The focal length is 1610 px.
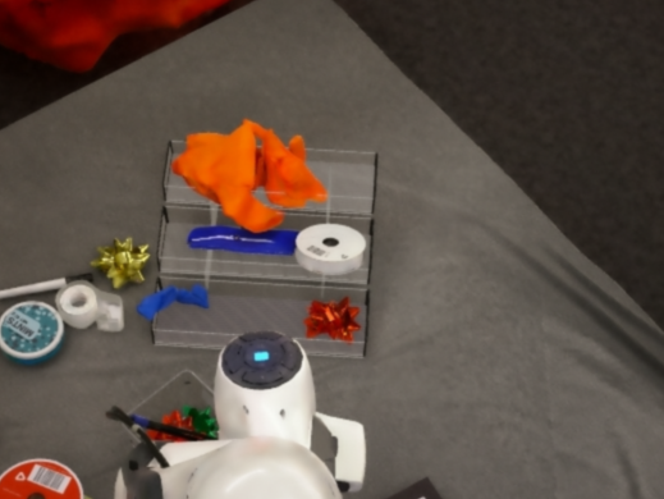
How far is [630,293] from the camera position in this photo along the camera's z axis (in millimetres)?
2813

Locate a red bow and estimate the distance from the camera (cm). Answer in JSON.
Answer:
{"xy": [323, 317], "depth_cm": 187.6}

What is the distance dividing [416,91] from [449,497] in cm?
59.0

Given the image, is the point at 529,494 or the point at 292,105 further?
the point at 292,105

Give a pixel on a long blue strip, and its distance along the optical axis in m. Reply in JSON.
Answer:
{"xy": [211, 241], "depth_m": 1.921}

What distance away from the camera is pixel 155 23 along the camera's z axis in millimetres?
2963

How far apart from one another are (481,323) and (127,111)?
550 mm

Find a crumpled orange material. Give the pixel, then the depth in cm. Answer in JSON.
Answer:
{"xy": [214, 154], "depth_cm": 189.1}

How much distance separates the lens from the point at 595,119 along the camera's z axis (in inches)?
119.52

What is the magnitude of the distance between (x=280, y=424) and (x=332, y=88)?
886mm

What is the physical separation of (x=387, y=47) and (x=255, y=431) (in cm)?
190.0

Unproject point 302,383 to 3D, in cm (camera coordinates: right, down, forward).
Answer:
(-2.4, 11.1, 133.4)

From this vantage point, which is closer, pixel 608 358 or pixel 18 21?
pixel 608 358

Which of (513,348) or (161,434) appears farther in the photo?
(513,348)

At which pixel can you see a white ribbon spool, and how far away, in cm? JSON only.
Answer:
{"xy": [315, 252], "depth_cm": 187.6}

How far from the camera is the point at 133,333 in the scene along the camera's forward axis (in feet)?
6.256

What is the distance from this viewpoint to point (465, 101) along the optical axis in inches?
120.31

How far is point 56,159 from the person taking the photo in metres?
2.054

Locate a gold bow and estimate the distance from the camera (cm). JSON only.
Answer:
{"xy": [115, 259], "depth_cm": 195.2}

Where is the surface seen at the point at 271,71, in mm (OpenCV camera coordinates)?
(-80, -238, 2144)

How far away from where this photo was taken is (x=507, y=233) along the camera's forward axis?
1.995m

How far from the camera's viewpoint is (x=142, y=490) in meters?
1.160
